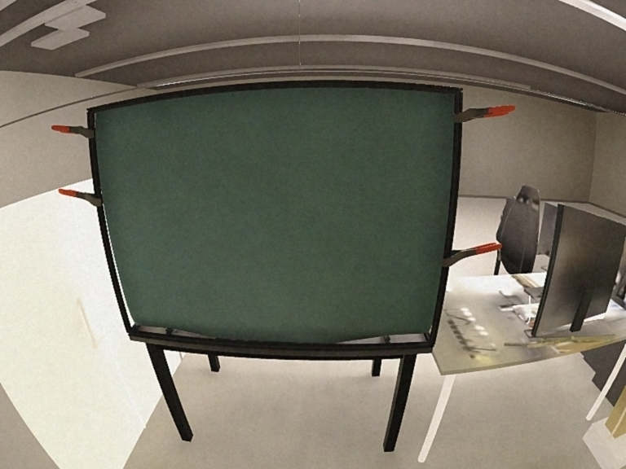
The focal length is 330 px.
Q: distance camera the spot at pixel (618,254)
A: About 106.1 cm from the camera.
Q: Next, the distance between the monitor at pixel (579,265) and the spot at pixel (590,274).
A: Best guess: 11.0 cm.
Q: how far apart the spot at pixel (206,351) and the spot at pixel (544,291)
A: I'd say 139.6 cm.
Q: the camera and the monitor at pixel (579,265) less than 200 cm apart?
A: yes
